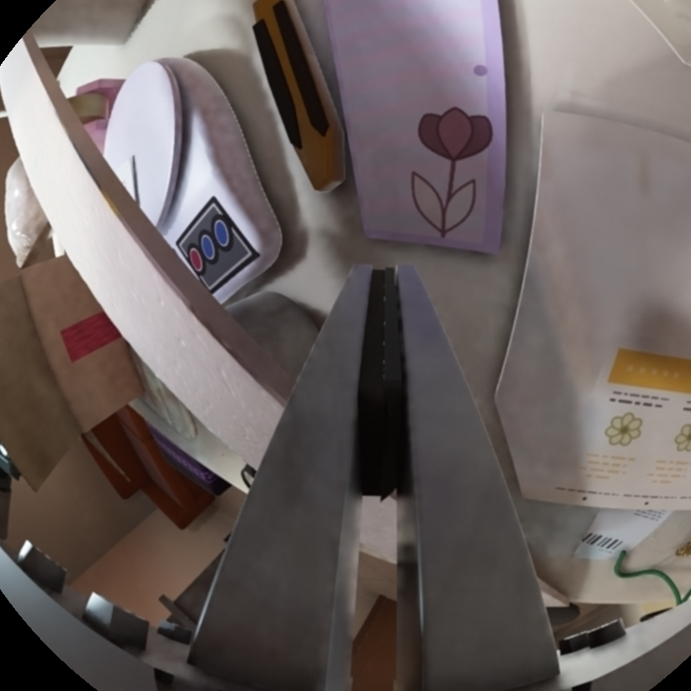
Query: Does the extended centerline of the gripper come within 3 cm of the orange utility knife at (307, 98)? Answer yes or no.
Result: no
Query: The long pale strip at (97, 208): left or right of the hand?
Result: left
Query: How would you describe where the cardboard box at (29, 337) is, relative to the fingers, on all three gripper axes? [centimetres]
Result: left 42.7 cm, down 8.4 cm and forward 10.2 cm
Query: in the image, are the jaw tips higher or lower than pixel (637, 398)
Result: higher
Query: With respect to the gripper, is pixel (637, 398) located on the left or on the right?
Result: right
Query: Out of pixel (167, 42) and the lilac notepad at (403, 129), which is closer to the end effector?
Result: the lilac notepad at (403, 129)
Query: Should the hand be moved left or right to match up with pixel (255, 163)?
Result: left
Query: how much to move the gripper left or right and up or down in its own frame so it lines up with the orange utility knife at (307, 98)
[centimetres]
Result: left 3.7 cm and up 7.0 cm
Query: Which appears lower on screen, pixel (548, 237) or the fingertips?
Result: the fingertips
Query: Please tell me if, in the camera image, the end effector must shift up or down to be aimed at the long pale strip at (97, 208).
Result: up
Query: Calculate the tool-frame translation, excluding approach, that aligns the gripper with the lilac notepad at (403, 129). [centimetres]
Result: right 0.8 cm and up 5.0 cm
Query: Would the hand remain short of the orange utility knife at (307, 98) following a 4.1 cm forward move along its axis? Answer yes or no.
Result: yes
